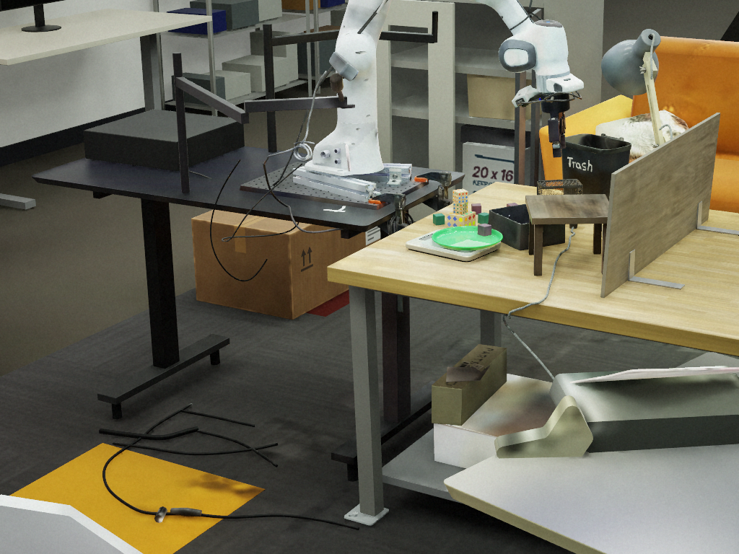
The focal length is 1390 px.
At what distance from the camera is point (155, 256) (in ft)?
14.154

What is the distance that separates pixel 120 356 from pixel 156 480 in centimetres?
97.8

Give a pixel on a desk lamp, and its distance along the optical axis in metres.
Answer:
(620,61), 3.605 metres

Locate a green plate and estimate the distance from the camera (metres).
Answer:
(458, 241), 3.441 metres

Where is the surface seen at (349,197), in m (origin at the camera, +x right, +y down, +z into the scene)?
(-0.054, -0.217, 3.772)

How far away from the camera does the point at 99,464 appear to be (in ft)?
13.124

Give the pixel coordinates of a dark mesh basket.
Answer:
(580, 185)

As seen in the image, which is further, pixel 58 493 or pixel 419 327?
pixel 419 327

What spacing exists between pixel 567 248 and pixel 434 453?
67.7 centimetres

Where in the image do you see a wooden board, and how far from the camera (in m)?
(652,189), 3.248 m

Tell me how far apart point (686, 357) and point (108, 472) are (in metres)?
1.972

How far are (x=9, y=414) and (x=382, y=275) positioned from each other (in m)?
1.617

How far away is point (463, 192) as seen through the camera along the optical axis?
3.571 m

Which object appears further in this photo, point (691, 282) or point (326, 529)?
point (326, 529)

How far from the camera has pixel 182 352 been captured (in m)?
4.568

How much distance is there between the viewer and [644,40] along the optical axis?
3.534 metres

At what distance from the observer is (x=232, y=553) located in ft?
11.494

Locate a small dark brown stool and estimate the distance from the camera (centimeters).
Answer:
(540,210), 327.5 centimeters

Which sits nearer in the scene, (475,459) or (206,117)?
(475,459)

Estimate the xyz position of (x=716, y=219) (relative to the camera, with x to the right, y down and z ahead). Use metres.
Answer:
(0.922, -0.153, 3.689)

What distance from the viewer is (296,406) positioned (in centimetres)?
436.0

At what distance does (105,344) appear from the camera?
490.6 cm
